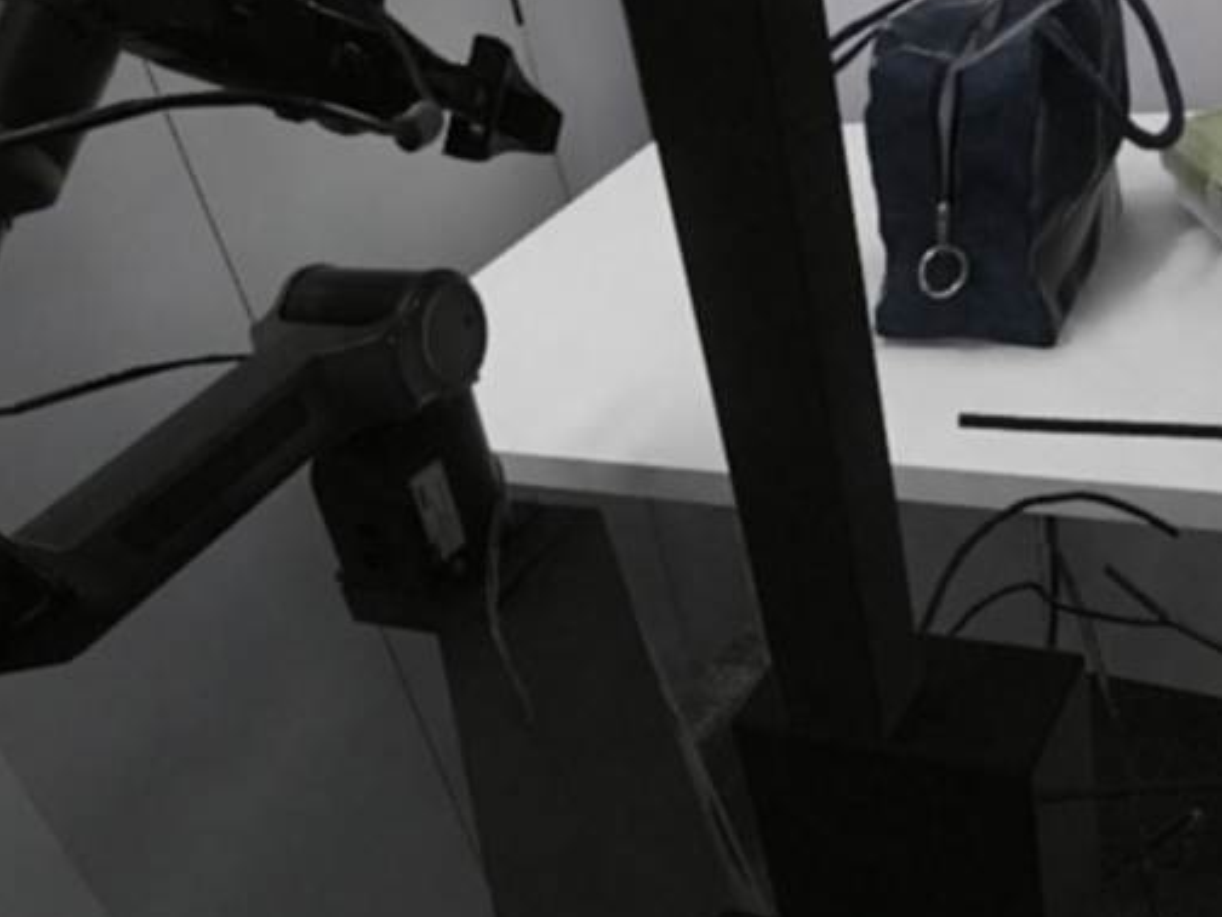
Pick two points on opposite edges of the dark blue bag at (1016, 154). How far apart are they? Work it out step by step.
Physical span ~ 20.2 cm
Edge pixels: (870, 177), (1182, 129)
Span in pixels = sqrt((1182 - 870)**2 + (177 - 129)**2) = 316 px
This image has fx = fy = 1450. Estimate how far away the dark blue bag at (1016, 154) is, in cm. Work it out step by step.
Depth = focal length * physical span / span in pixels = 1450 * 20.2 / 316 = 92.7 cm
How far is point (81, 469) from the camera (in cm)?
99.2
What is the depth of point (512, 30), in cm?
133.5
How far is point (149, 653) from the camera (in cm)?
106.3
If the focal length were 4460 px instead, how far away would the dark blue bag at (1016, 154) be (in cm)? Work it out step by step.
Depth = focal length * physical span / span in pixels = 4460 * 20.2 / 316 = 285.1 cm
